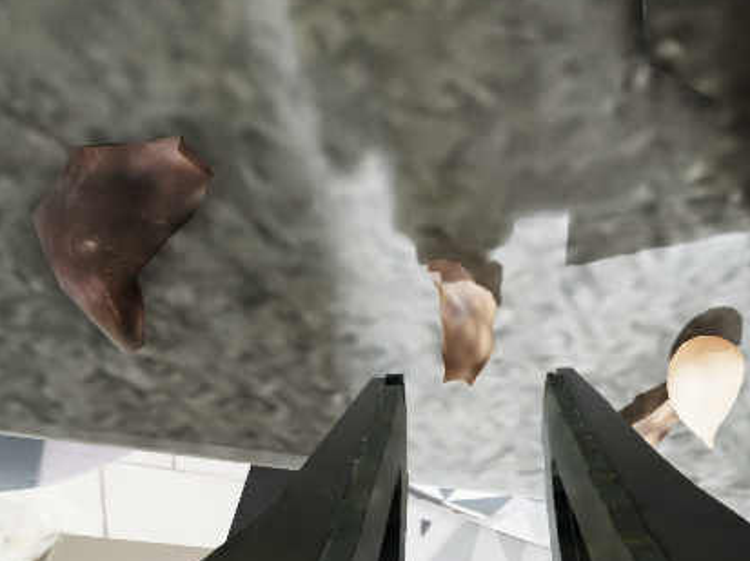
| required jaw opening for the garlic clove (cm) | 1.4 |
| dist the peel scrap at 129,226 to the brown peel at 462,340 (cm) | 6.4 |
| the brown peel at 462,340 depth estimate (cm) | 12.2 |
